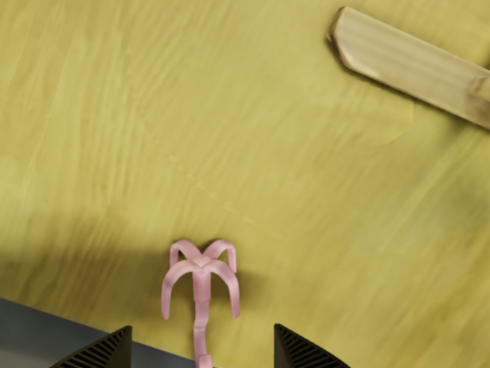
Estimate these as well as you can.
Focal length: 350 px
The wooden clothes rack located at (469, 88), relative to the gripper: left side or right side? right
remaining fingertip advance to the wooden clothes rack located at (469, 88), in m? approximately 0.032m
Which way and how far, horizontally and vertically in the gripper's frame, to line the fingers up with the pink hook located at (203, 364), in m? 0.002m to the left; 0.052m down
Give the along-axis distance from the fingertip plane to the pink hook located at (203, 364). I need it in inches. approximately 2.6in
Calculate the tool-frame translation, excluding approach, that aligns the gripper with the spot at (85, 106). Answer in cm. 8.4cm to the left; 13.2cm up
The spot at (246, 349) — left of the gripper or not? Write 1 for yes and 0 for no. 0
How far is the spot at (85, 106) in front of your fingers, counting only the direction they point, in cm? approximately 5.1cm
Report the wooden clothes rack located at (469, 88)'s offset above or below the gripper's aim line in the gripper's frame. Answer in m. 0.141m up
